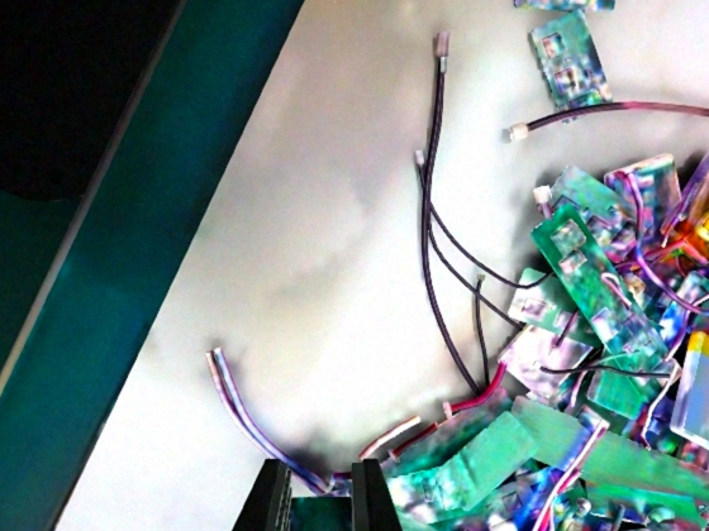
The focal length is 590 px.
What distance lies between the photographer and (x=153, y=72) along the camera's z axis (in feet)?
0.635

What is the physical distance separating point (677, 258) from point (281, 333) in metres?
0.134

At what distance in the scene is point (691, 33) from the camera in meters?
0.197

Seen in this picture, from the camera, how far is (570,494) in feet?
0.635

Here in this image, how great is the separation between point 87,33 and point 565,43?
0.406m

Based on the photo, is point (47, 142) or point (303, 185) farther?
point (47, 142)

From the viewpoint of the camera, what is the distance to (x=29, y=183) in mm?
474

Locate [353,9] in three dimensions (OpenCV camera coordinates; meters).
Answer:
(0.000, -0.083, 0.193)

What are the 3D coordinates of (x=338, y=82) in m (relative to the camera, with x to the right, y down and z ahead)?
(-0.005, -0.060, 0.195)

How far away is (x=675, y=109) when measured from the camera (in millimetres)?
193

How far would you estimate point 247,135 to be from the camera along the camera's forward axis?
7.69 inches

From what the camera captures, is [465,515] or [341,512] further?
[465,515]

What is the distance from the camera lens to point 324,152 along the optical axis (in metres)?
0.197

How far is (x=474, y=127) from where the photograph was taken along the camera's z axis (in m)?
0.197

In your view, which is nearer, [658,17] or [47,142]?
[658,17]

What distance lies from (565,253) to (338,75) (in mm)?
92

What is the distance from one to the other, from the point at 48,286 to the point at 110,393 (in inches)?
1.68
